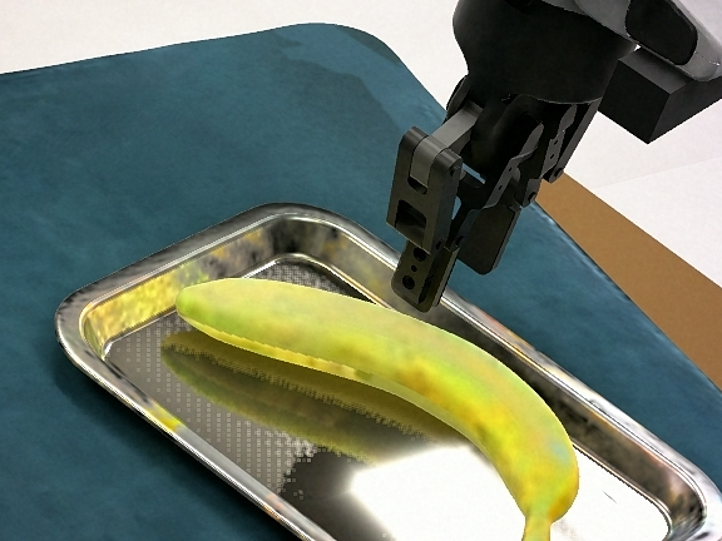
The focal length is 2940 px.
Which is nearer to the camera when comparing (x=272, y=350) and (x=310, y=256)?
(x=272, y=350)

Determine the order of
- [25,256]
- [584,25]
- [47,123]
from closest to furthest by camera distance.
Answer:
[584,25]
[25,256]
[47,123]

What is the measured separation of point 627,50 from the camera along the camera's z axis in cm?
118.8

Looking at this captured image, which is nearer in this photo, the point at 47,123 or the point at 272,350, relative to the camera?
the point at 272,350

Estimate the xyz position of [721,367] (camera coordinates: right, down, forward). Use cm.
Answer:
(24.8, 6.7, 201.8)

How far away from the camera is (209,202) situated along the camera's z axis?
4.347 ft

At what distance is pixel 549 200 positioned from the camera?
2.109 m

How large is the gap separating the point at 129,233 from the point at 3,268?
0.231 ft

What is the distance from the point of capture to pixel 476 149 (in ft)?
3.958

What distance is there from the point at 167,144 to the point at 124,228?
0.246 ft

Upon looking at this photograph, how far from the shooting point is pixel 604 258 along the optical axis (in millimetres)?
2076

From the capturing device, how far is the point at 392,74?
1.461 meters

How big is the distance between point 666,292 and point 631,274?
28mm

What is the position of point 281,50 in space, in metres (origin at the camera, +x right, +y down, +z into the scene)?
(-0.039, -0.108, 1.447)

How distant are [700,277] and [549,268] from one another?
0.729 metres

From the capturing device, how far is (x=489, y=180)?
122.1 centimetres

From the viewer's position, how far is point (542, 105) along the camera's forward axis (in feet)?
4.026
